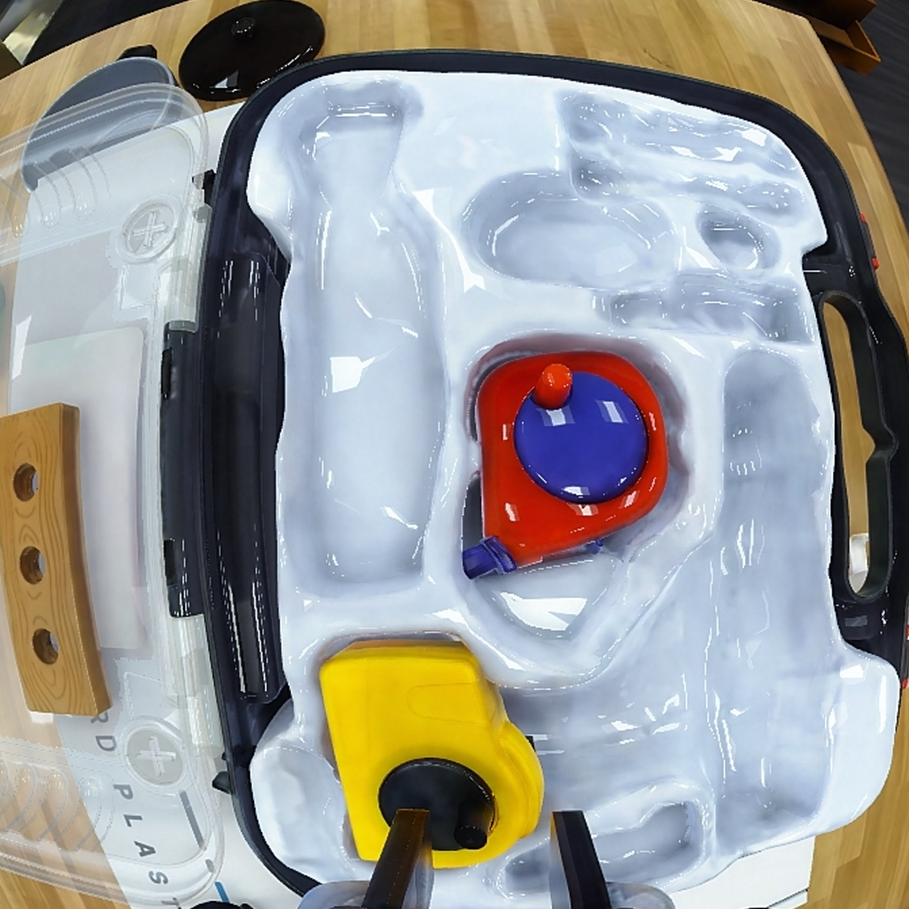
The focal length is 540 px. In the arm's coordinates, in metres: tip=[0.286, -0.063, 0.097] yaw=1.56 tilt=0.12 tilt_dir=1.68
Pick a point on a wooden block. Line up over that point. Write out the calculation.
Wooden block: at (77, 666)
Going straight down, the gripper lands at: (488, 830)
Offset right in the image ≈ -0.145 m
Offset up in the image ≈ 0.021 m
Image right, in the arm's axes = (cos(yaw), sin(yaw)) = (cos(1.56), sin(1.56)) = (0.011, 1.000)
Image up, in the arm's axes = (-sin(yaw), cos(yaw)) = (-1.000, 0.011)
Move = offset right * image right + offset up * image up = -0.145 * (0.011, 1.000) + 0.021 * (-1.000, 0.011) = (-0.023, -0.145) m
Target = tip + move = (0.286, -0.063) + (-0.023, -0.145) = (0.263, -0.208) m
Distance to move = sqrt((-0.023)^2 + (-0.145)^2) = 0.147 m
Lined up to begin with (within 0.02 m)? 0.147 >= 0.02, so no
